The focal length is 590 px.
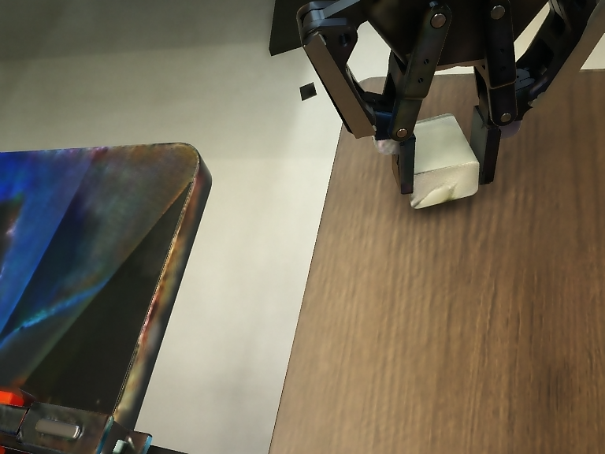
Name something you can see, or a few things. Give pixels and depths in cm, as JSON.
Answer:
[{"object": "white charger", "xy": [436, 159], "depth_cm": 31.1}]

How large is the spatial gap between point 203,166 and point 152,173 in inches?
1.20

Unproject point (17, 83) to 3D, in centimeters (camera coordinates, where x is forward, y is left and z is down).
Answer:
(179.6, 87.1, -43.7)

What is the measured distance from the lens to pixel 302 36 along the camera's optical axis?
24.5 centimetres

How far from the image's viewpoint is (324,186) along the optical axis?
1284mm

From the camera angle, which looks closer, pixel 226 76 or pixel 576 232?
pixel 576 232

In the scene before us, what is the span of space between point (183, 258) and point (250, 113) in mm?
1192

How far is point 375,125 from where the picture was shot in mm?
283

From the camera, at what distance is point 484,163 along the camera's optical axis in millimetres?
302

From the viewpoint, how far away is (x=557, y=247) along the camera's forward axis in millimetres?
304

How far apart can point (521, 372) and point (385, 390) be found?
0.064 meters

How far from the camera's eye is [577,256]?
0.299 m

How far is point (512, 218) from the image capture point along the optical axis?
320 millimetres

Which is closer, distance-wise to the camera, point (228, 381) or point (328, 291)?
point (328, 291)

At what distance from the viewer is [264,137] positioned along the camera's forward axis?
4.636 feet

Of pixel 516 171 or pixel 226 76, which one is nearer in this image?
pixel 516 171

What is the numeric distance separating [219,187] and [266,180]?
0.114m

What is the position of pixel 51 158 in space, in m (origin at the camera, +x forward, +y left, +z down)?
(0.377, 0.161, -0.044)
